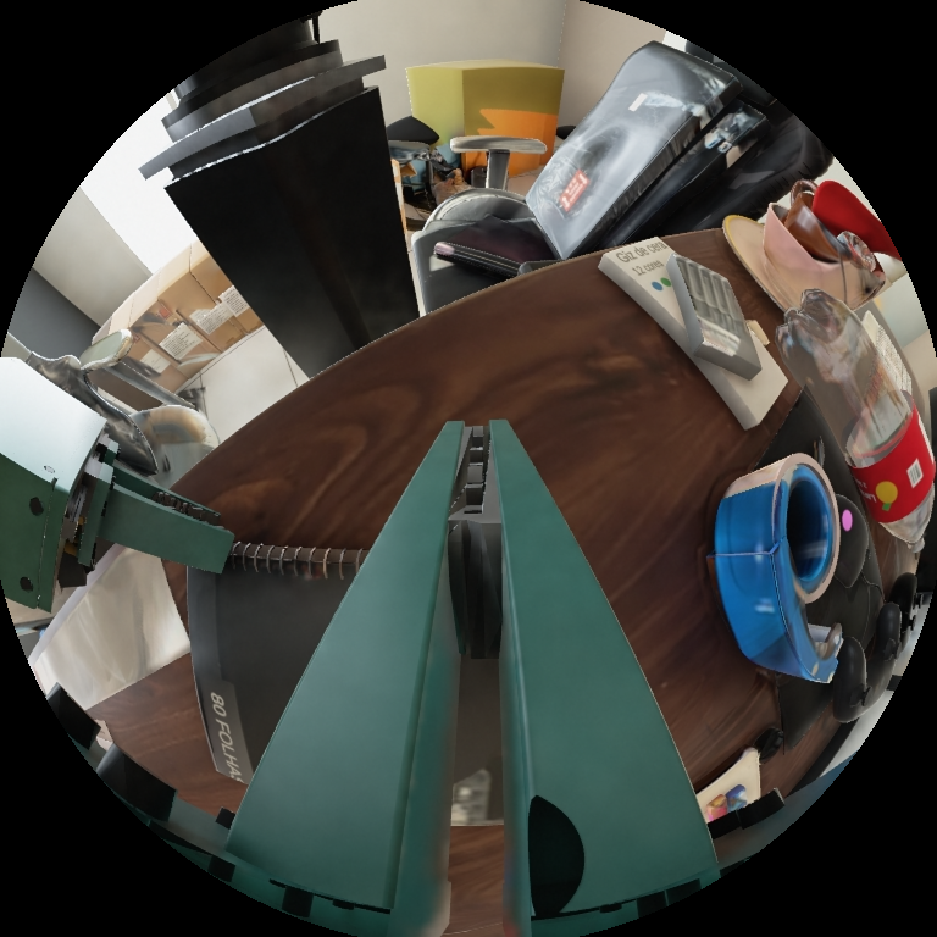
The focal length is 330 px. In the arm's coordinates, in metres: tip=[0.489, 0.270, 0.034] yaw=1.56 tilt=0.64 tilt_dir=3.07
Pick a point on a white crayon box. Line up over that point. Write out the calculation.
White crayon box: at (746, 397)
Spot straight below the gripper: (473, 516)
Offset right in the picture ≈ 0.196 m
Offset up in the picture ≈ 0.070 m
Picture right, in the arm's axes = (cos(yaw), sin(yaw)) = (cos(1.56), sin(1.56)) = (0.011, 1.000)
Picture up, in the arm's axes = (-sin(yaw), cos(yaw)) = (-1.000, 0.011)
Move = offset right × picture right + offset up × picture up = 0.196 × (0.011, 1.000) + 0.070 × (-1.000, 0.011) = (-0.068, 0.197) m
Target = tip + move = (0.489, 0.270) + (-0.068, 0.197) = (0.421, 0.467) m
Length of the move = √((-0.068)² + 0.197²) = 0.208 m
Lined up before the move (within 0.02 m)? 0.208 ≥ 0.02, so no
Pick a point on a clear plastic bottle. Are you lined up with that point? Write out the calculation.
Clear plastic bottle: at (815, 347)
Spot straight below the gripper: (473, 516)
Offset right in the picture ≈ 0.276 m
Offset up in the picture ≈ 0.106 m
Picture right, in the arm's axes = (cos(yaw), sin(yaw)) = (cos(1.56), sin(1.56)) = (0.011, 1.000)
Picture up, in the arm's axes = (-sin(yaw), cos(yaw)) = (-1.000, 0.011)
Move = offset right × picture right + offset up × picture up = 0.276 × (0.011, 1.000) + 0.106 × (-1.000, 0.011) = (-0.103, 0.277) m
Target = tip + move = (0.489, 0.270) + (-0.103, 0.277) = (0.386, 0.547) m
Length of the move = √((-0.103)² + 0.277²) = 0.296 m
Lined up (within 0.02 m)? 0.296 ≥ 0.02, so no
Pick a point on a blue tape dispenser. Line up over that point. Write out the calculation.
Blue tape dispenser: at (789, 519)
Spot straight below the gripper: (473, 516)
Offset right in the picture ≈ 0.210 m
Offset up in the picture ≈ -0.019 m
Picture right, in the arm's axes = (cos(yaw), sin(yaw)) = (cos(1.56), sin(1.56)) = (0.011, 1.000)
Picture up, in the arm's axes = (-sin(yaw), cos(yaw)) = (-1.000, 0.011)
Move = offset right × picture right + offset up × picture up = 0.210 × (0.011, 1.000) + (-0.019) × (-1.000, 0.011) = (0.021, 0.210) m
Target = tip + move = (0.489, 0.270) + (0.021, 0.210) = (0.510, 0.480) m
Length of the move = √(0.021² + 0.210²) = 0.211 m
Lined up before the move (within 0.02 m)? 0.211 ≥ 0.02, so no
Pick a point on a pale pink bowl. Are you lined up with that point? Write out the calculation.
Pale pink bowl: at (786, 269)
Spot straight below the gripper: (473, 516)
Offset right in the picture ≈ 0.353 m
Offset up in the picture ≈ 0.237 m
Picture right, in the arm's axes = (cos(yaw), sin(yaw)) = (cos(1.56), sin(1.56)) = (0.011, 1.000)
Picture up, in the arm's axes = (-sin(yaw), cos(yaw)) = (-1.000, 0.011)
Move = offset right × picture right + offset up × picture up = 0.353 × (0.011, 1.000) + 0.237 × (-1.000, 0.011) = (-0.233, 0.356) m
Target = tip + move = (0.489, 0.270) + (-0.233, 0.356) = (0.256, 0.626) m
Length of the move = √((-0.233)² + 0.356²) = 0.425 m
Lined up (within 0.02 m)? 0.425 ≥ 0.02, so no
